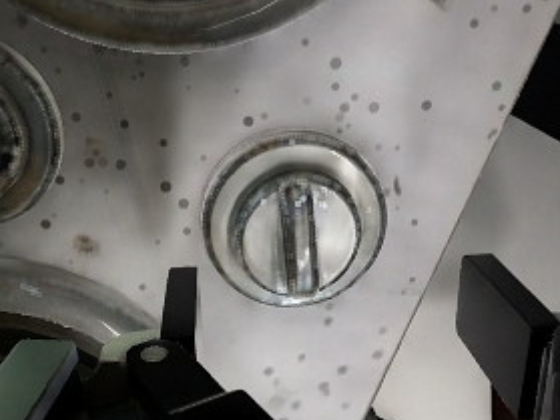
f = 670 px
The spot at pixel [504, 161] has a depth from the camera of eighty-one centimetres.
The distance from the camera to the spot at pixel [550, 85] minus the distance to the stove knob seen at [300, 246] comes out to thirty-four centimetres.
Measured from the camera, the closer of the spot at pixel [225, 214] and the spot at pixel [462, 414] is the spot at pixel [225, 214].
The 3D distance between the spot at pixel [280, 270] and the spot at pixel [504, 161] comes to sixty-eight centimetres.
From where the picture was taken, the spot at pixel [280, 270] is about nineteen centimetres away.
From the viewpoint of this photo, the spot at pixel [296, 266] is eighteen centimetres away.
The Euclidean distance from the stove knob seen at [300, 246] to the spot at pixel [550, 85] measures forty-one centimetres.
